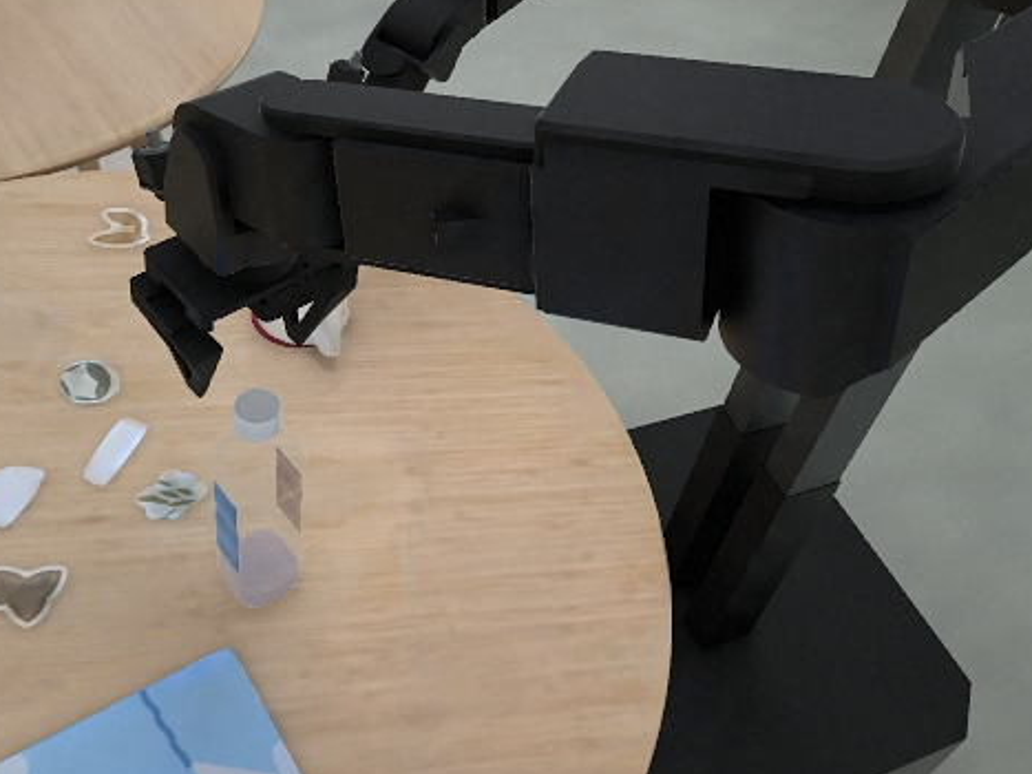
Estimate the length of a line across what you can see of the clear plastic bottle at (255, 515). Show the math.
Real size: about 6.5 cm
Edge pixels: (214, 515), (302, 515)
Size in pixels = 302 - 214 = 88 px
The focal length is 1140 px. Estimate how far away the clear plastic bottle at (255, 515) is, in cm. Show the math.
Distance from the camera = focal length * real size / size in pixels = 1140 * 6.5 / 88 = 84.2 cm
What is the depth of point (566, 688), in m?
0.892
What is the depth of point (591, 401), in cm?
110.3
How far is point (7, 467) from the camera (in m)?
0.952
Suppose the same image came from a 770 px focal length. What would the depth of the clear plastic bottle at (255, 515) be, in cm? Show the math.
Distance from the camera = focal length * real size / size in pixels = 770 * 6.5 / 88 = 56.9 cm
